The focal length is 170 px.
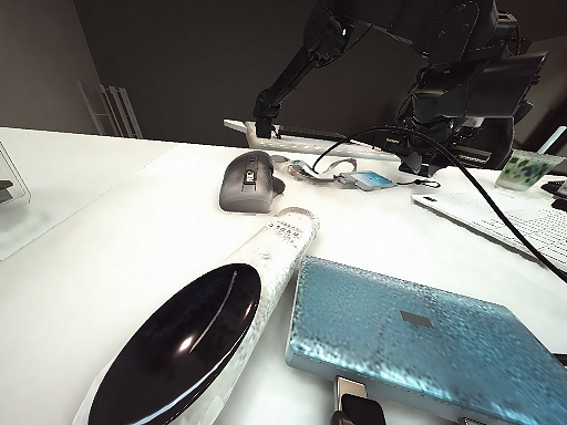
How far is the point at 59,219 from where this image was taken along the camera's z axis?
13.7 cm

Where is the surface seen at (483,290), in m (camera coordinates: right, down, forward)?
(0.156, 0.061, 0.130)

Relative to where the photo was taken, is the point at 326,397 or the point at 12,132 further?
the point at 12,132

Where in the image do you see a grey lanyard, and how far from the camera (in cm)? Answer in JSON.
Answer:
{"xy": [295, 167], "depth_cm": 32.6}

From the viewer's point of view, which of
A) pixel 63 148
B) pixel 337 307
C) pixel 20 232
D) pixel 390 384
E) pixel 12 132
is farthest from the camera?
pixel 12 132

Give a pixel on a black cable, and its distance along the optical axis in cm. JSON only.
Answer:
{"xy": [482, 192], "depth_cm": 15.0}

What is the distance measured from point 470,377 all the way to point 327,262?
7.1 cm

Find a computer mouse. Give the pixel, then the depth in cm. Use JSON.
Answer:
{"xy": [257, 170], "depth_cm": 19.0}

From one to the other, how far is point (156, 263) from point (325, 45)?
491 millimetres

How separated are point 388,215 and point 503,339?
15.6 centimetres

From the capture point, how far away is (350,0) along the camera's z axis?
0.301 m

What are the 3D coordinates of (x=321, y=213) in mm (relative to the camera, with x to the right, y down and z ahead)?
(47, 1, 205)

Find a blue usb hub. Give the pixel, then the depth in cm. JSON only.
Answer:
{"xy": [340, 337], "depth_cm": 7.3}

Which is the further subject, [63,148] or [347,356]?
[63,148]

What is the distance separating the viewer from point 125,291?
0.095 meters

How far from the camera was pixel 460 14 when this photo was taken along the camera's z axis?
0.663ft

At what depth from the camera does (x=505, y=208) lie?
0.918ft

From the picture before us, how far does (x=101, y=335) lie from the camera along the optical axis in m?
0.077

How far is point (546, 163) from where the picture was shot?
398 mm

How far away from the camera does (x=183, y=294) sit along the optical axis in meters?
0.071

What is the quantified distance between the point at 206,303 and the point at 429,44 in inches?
15.40
